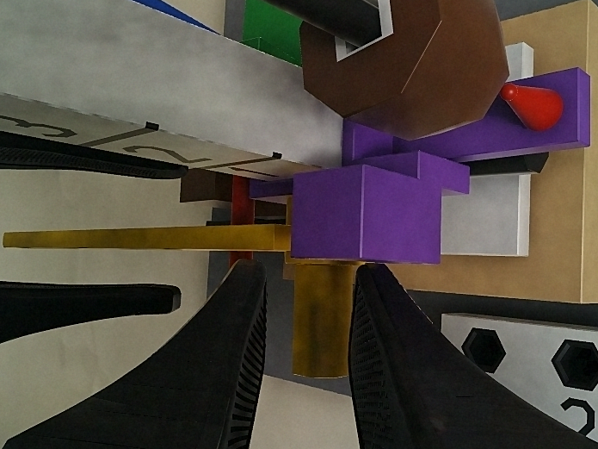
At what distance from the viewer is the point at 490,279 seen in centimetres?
14.8

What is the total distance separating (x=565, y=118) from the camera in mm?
108

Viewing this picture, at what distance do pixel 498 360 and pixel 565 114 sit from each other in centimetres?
7.9

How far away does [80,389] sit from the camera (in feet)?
1.26

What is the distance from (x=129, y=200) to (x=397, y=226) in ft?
0.93

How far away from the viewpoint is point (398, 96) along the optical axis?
0.226 ft

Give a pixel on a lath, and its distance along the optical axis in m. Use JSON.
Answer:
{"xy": [158, 238], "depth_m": 0.162}

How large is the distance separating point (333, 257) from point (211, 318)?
0.02 meters

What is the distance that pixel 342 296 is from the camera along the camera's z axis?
0.450 feet

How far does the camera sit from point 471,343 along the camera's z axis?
168 millimetres

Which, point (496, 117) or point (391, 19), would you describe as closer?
point (391, 19)

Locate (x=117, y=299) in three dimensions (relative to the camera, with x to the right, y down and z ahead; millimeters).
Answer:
(-48, 20, 153)

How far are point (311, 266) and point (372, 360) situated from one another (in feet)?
0.12

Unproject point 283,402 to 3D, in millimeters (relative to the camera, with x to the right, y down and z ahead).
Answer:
(-7, 77, 252)

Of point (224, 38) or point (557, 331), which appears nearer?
point (224, 38)

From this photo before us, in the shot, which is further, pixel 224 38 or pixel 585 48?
pixel 585 48

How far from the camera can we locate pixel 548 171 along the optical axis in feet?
0.46

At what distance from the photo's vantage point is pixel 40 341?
1.430 feet
